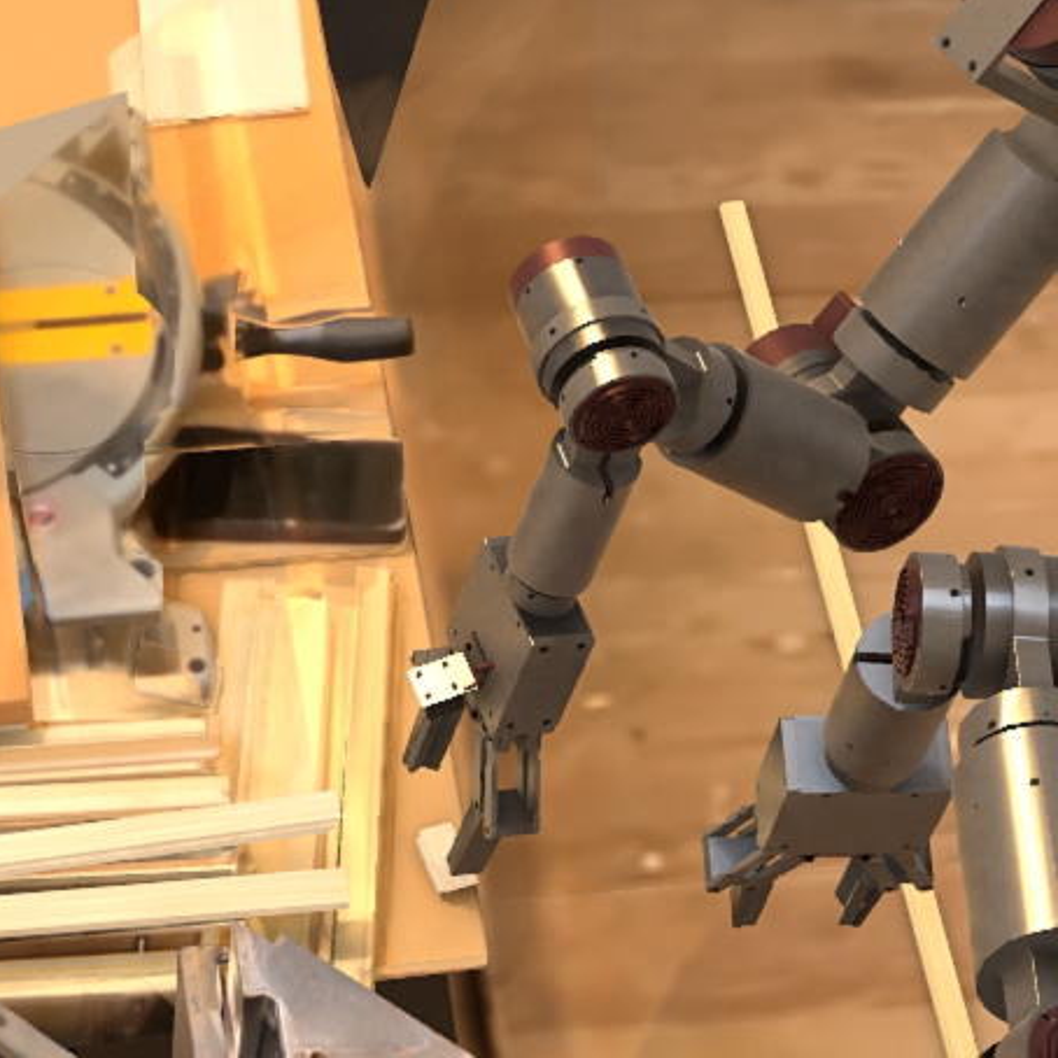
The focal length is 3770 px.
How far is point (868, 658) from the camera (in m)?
1.714
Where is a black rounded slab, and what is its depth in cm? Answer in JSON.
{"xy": [229, 509], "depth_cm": 247.7}
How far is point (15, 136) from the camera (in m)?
2.604
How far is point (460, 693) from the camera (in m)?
2.139
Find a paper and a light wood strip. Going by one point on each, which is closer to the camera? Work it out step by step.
Paper: at (252, 43), depth ~ 278.9 cm
Light wood strip: at (50, 849), depth ~ 219.4 cm
Compare the depths: 219.4 < 278.9
Answer: light wood strip
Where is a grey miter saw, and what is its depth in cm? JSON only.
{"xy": [1, 369], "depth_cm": 246.0}
